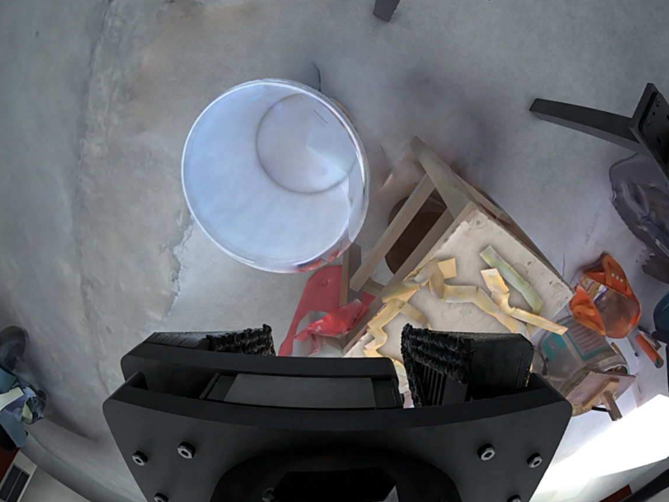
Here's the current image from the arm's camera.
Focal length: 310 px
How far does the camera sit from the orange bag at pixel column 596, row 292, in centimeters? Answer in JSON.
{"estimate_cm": 89.9}
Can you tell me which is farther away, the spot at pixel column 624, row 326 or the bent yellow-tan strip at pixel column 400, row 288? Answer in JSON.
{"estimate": "spot at pixel column 624, row 326"}
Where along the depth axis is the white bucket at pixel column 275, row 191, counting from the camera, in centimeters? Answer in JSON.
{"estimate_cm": 77.3}
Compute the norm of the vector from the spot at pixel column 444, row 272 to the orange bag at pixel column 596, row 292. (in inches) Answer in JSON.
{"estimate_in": 39.9}
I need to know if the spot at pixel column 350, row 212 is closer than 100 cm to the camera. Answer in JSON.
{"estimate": true}
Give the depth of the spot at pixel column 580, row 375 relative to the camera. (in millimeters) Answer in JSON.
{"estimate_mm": 765}
